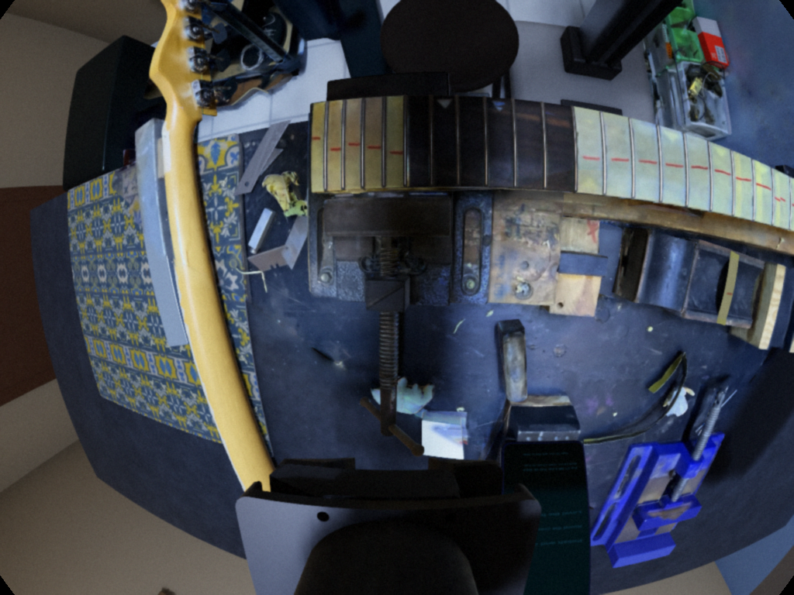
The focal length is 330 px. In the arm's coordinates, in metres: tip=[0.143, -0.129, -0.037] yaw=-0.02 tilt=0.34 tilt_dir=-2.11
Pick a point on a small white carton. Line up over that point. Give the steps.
Small white carton: pixel (438, 440)
Going straight down, the gripper lands at: (400, 439)
Offset right in the image ≈ 0.024 m
Offset up in the image ≈ -0.059 m
Image right, in the arm's axes = (cos(yaw), sin(yaw)) = (cos(-0.02), sin(-0.02)) = (1.000, -0.020)
Image up, in the arm's axes = (-sin(yaw), cos(yaw)) = (0.020, 1.000)
Move = offset right × image right + offset up × image up = 0.024 × (1.000, -0.020) + (-0.059) × (0.020, 1.000) = (0.023, -0.059) m
Target = tip + move = (0.143, -0.129) + (0.023, -0.059) = (0.166, -0.188) m
Length of the move = √(0.023² + (-0.059)²) = 0.063 m
Lined up before moving (within 0.02 m)? 0.063 ≥ 0.02, so no
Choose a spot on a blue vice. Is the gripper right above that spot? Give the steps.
Blue vice: pixel (631, 544)
Going straight down, the gripper lands at: (400, 439)
Offset right in the image ≈ 0.303 m
Offset up in the image ≈ -0.241 m
Image right, in the arm's axes = (cos(yaw), sin(yaw)) = (cos(-0.02), sin(-0.02)) = (1.000, -0.020)
Image up, in the arm's axes = (-sin(yaw), cos(yaw)) = (0.020, 1.000)
Move = offset right × image right + offset up × image up = 0.303 × (1.000, -0.020) + (-0.241) × (0.020, 1.000) = (0.298, -0.247) m
Target = tip + move = (0.143, -0.129) + (0.298, -0.247) = (0.441, -0.376) m
Length of the move = √(0.298² + (-0.247)²) = 0.387 m
Lined up (within 0.02 m)? 0.387 ≥ 0.02, so no
